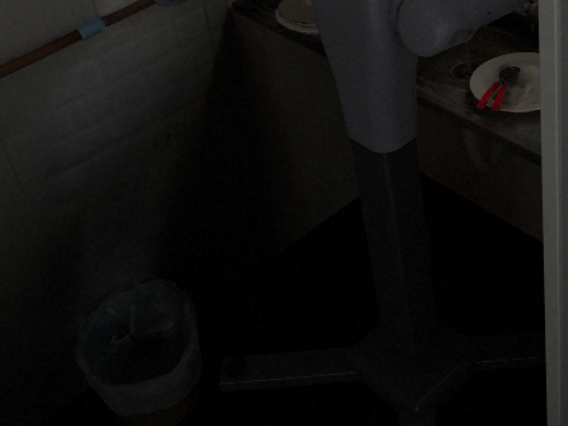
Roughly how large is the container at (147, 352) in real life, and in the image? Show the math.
Physical size ≈ 31.4 cm
Edges: (77, 363), (198, 335)
Size in pixels = √((198 - 77)² + (363 - 335)²) = 124 px
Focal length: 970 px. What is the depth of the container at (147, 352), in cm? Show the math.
Depth = focal length · physical size / size in pixels = 970 · 31.4 / 124 = 245.6 cm
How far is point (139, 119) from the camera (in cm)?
255.7
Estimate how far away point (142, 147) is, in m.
2.595
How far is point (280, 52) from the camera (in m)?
2.835
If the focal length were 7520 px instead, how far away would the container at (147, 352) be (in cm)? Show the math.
Depth = focal length · physical size / size in pixels = 7520 · 31.4 / 124 = 1904.3 cm
